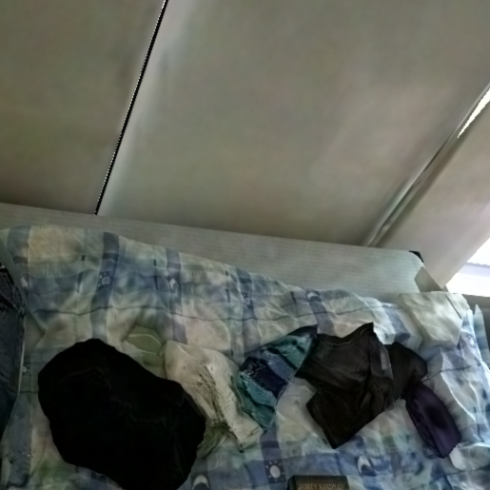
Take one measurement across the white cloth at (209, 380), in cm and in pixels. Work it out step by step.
Actual size ≈ 36.8 cm
Endpoints: (175, 341), (258, 436)
Apparent size = √((258 − 175)² + (436 − 341)²) = 126 px
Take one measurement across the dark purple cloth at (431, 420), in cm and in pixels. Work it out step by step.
Actual size ≈ 25.8 cm
Endpoints: (412, 385), (450, 452)
Apparent size = √((450 − 412)² + (452 − 385)²) = 77 px
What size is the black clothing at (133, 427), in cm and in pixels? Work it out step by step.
Actual size ≈ 48.4 cm
Endpoints: (38, 376), (194, 460)
Apparent size = √((194 − 38)² + (460 − 376)²) = 177 px
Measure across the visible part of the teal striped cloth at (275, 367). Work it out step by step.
Actual size ≈ 15.3 cm
Endpoints: (249, 354), (293, 377)
Apparent size = √((293 − 249)² + (377 − 354)²) = 50 px
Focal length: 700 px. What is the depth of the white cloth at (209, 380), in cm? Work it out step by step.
Depth = focal length × actual size / apparent size = 700 × 36.8 / 126 = 204.4 cm
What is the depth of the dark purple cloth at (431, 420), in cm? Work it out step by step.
Depth = focal length × actual size / apparent size = 700 × 25.8 / 77 = 234.5 cm
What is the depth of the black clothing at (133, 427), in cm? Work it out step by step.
Depth = focal length × actual size / apparent size = 700 × 48.4 / 177 = 191.4 cm
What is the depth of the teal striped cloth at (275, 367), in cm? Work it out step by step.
Depth = focal length × actual size / apparent size = 700 × 15.3 / 50 = 214.2 cm
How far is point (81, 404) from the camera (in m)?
1.816
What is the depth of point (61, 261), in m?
2.092
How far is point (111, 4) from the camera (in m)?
1.892
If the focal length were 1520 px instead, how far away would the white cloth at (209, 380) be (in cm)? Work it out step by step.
Depth = focal length × actual size / apparent size = 1520 × 36.8 / 126 = 443.9 cm
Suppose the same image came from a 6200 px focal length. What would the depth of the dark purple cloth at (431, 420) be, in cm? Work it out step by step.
Depth = focal length × actual size / apparent size = 6200 × 25.8 / 77 = 2077.4 cm
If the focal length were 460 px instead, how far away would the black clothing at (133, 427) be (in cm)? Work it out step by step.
Depth = focal length × actual size / apparent size = 460 × 48.4 / 177 = 125.8 cm
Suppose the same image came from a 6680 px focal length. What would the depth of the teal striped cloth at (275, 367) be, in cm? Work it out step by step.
Depth = focal length × actual size / apparent size = 6680 × 15.3 / 50 = 2044.1 cm
